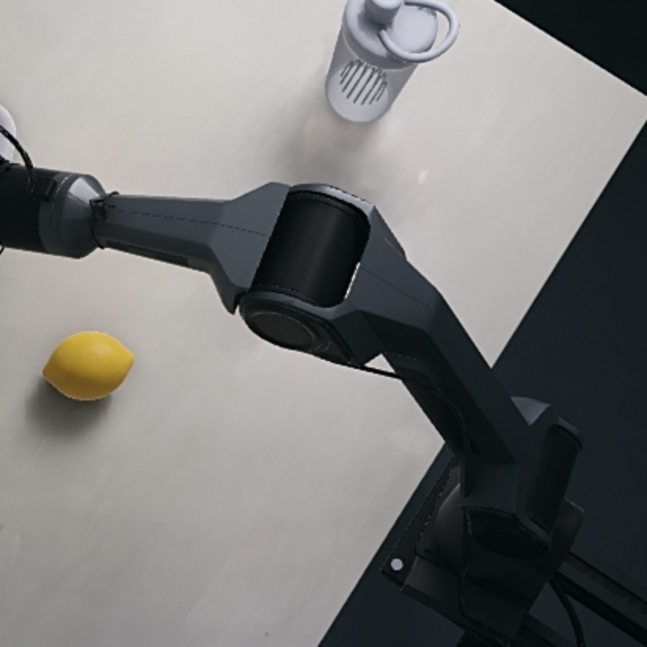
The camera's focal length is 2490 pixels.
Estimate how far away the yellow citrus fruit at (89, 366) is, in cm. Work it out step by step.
Physical size ≈ 5.6 cm
Opposite edges: (57, 345), (119, 386)
Size in pixels = √((119 − 57)² + (386 − 345)²) = 74 px
Depth = focal length × physical size ÷ size in pixels = 2490 × 5.6 ÷ 74 = 188.4 cm
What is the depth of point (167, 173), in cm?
201.7
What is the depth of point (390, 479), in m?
1.947
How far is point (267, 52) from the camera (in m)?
2.076
